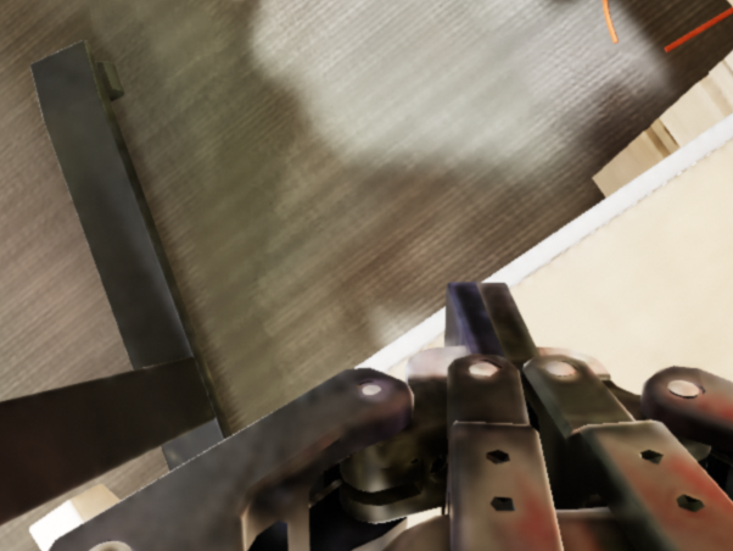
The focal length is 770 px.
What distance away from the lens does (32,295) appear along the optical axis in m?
1.032

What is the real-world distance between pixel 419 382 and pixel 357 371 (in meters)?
0.014

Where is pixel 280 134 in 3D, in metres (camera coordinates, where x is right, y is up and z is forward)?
(-0.111, 0.181, 0.988)

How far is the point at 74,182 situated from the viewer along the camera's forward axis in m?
0.936

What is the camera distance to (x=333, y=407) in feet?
0.373

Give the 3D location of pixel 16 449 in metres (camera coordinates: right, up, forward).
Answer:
(-0.244, -0.121, 0.538)

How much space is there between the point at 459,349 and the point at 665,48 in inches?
35.19

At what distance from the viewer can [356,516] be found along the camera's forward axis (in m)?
0.122

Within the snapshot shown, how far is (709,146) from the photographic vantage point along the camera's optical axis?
0.255 meters

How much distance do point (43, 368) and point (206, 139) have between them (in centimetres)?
37.6

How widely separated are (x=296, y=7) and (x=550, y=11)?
1.056ft

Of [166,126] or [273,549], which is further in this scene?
[166,126]

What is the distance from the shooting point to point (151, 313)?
3.013 ft

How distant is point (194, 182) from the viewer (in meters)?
1.003

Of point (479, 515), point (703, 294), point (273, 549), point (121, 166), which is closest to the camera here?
point (479, 515)

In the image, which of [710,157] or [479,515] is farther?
[710,157]

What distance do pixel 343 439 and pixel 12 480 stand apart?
490mm

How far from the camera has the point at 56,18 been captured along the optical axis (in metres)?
1.035

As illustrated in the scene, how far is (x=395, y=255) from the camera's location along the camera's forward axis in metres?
0.964

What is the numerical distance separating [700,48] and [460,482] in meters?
0.961

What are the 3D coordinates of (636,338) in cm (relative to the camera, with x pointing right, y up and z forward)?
(9.0, -2.1, 25.5)

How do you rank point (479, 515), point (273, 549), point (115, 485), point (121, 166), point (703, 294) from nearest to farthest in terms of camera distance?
point (479, 515) → point (273, 549) → point (703, 294) → point (121, 166) → point (115, 485)

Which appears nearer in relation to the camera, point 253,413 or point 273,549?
point 273,549
